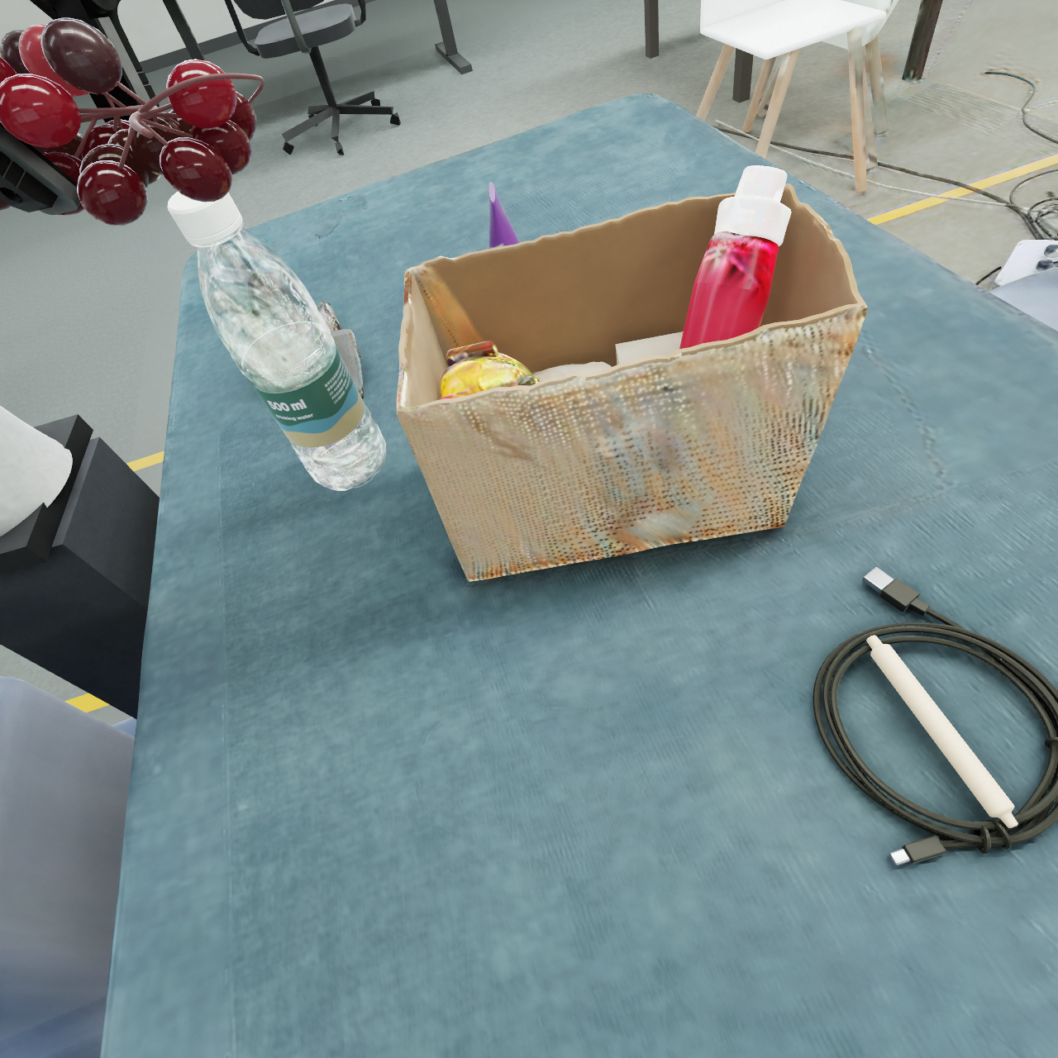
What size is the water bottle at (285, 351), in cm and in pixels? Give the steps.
Physical size: about 19.2 cm
Edges: (221, 239), (361, 485)
Size in the image = sqrt((361 - 221)^2 + (485 - 239)^2) = 283 px
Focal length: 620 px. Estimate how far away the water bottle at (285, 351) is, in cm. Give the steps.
Depth = focal length * physical size / size in the image = 620 * 19.2 / 283 = 42.1 cm
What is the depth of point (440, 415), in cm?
30.5
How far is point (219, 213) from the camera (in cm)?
33.1
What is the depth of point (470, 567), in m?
0.406
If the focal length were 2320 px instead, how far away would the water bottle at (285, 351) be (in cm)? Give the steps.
Depth = focal length * physical size / size in the image = 2320 * 19.2 / 283 = 157.4 cm
